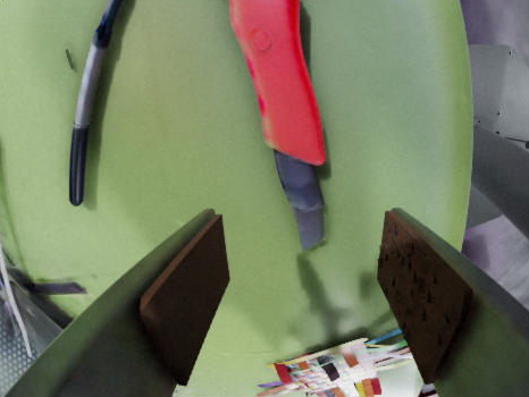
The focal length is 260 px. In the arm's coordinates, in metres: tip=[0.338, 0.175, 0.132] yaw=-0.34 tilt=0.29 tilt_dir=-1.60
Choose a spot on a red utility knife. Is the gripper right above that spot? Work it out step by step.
Red utility knife: pixel (262, 35)
Going straight down, the gripper lands at: (290, 164)
Offset right in the image ≈ -0.012 m
Offset up in the image ≈ 0.069 m
Image right, in the arm's axes = (cos(yaw), sin(yaw)) = (cos(-0.34), sin(-0.34)) = (0.943, -0.333)
Image up, in the arm's axes = (-sin(yaw), cos(yaw)) = (0.333, 0.943)
Move = offset right × image right + offset up × image up = -0.012 × (0.943, -0.333) + 0.069 × (0.333, 0.943) = (0.012, 0.069) m
Target = tip + move = (0.338, 0.175) + (0.012, 0.069) = (0.350, 0.244) m
Distance to move = √(0.012² + 0.069²) = 0.070 m
Lined up (within 0.02 m)? 0.070 ≥ 0.02, so no
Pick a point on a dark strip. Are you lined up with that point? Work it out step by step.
Dark strip: pixel (75, 286)
Going straight down, the gripper lands at: (290, 164)
Offset right in the image ≈ -0.225 m
Offset up in the image ≈ -0.107 m
Image right, in the arm's axes = (cos(yaw), sin(yaw)) = (cos(-0.34), sin(-0.34)) = (0.943, -0.333)
Image up, in the arm's axes = (-sin(yaw), cos(yaw)) = (0.333, 0.943)
Move = offset right × image right + offset up × image up = -0.225 × (0.943, -0.333) + (-0.107) × (0.333, 0.943) = (-0.248, -0.026) m
Target = tip + move = (0.338, 0.175) + (-0.248, -0.026) = (0.090, 0.149) m
Distance to move = √((-0.248)² + (-0.026)²) = 0.249 m
Lined up (within 0.02 m)? 0.249 ≥ 0.02, so no
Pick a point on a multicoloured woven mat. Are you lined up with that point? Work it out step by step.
Multicoloured woven mat: pixel (327, 369)
Going straight down, the gripper lands at: (290, 164)
Offset right in the image ≈ 0.042 m
Offset up in the image ≈ -0.279 m
Image right, in the arm's axes = (cos(yaw), sin(yaw)) = (cos(-0.34), sin(-0.34)) = (0.943, -0.333)
Image up, in the arm's axes = (-sin(yaw), cos(yaw)) = (0.333, 0.943)
Move = offset right × image right + offset up × image up = 0.042 × (0.943, -0.333) + (-0.279) × (0.333, 0.943) = (-0.053, -0.277) m
Target = tip + move = (0.338, 0.175) + (-0.053, -0.277) = (0.285, -0.102) m
Distance to move = √((-0.053)² + (-0.277)²) = 0.282 m
Lined up (within 0.02 m)? 0.282 ≥ 0.02, so no
